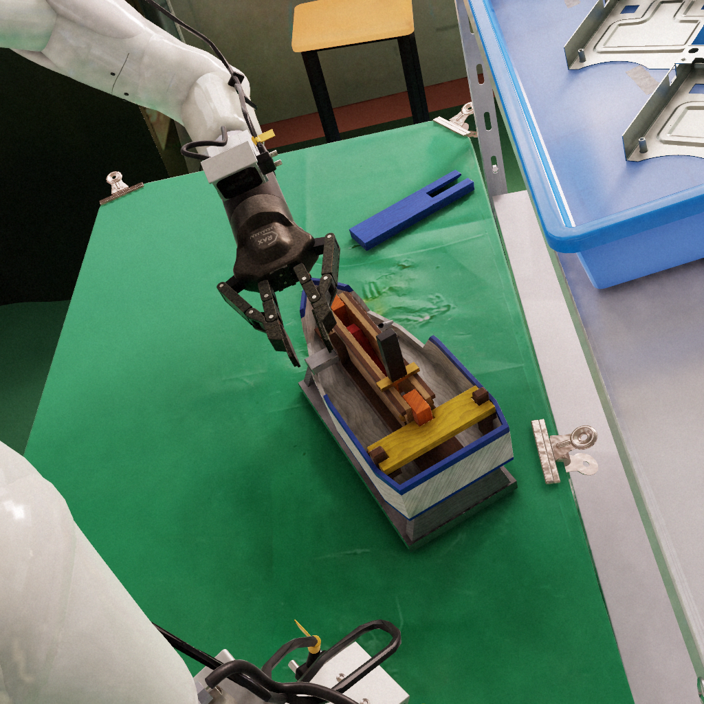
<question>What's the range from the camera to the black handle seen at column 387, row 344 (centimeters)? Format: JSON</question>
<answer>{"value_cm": 67.0}</answer>
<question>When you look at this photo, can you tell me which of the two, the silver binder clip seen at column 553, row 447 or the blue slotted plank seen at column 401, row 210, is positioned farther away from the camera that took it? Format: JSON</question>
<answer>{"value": "blue slotted plank"}</answer>
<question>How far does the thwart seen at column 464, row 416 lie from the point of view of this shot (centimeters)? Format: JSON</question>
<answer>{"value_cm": 68.4}</answer>
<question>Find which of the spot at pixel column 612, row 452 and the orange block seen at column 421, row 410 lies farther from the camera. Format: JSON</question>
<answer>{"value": "spot at pixel column 612, row 452"}</answer>
